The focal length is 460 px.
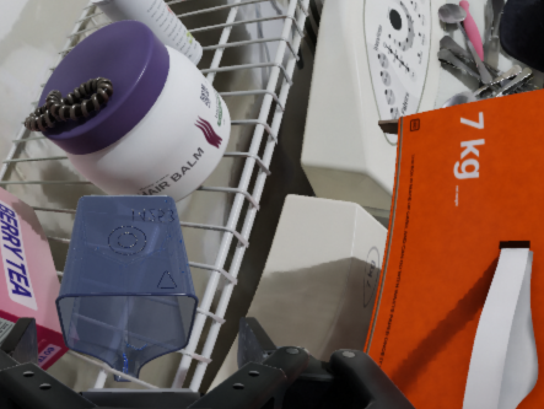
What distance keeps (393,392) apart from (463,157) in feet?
0.55

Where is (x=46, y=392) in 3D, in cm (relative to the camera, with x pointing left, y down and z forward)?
(5.2, 4.5, 9.3)

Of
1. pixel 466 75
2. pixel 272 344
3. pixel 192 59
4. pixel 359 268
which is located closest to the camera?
pixel 272 344

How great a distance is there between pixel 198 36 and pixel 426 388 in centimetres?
70.3

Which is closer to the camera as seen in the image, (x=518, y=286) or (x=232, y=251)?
(x=518, y=286)

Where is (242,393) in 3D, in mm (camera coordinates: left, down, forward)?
(6, 46, 106)

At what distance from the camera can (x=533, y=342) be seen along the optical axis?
179mm

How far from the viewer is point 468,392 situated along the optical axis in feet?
0.54

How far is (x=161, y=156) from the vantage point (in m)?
0.25

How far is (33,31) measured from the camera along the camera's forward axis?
0.47 metres

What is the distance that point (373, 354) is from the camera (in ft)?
0.76

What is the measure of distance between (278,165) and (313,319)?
0.63 meters

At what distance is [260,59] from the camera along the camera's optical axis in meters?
0.97

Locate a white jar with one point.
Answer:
(177, 146)

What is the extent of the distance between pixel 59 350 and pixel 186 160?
14.7cm

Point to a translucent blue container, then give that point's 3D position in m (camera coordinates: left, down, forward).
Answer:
[113, 238], at (0.074, 0.016, 0.205)

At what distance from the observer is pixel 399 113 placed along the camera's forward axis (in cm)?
56.0

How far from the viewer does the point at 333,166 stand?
0.54 metres

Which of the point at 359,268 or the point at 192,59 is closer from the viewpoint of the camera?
the point at 192,59
